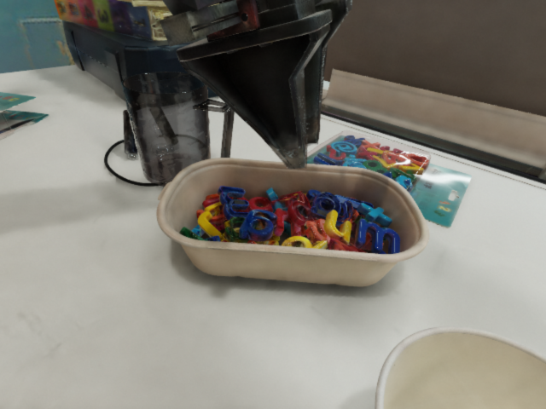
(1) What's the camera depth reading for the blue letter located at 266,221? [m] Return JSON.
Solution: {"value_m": 0.226}
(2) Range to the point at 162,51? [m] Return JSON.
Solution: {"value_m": 0.459}
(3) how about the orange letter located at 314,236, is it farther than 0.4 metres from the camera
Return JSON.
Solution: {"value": false}
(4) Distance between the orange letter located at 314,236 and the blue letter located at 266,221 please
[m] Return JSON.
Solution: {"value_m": 0.037}
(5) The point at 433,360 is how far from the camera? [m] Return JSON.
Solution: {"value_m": 0.112}
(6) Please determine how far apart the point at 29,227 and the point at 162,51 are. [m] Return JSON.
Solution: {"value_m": 0.325}
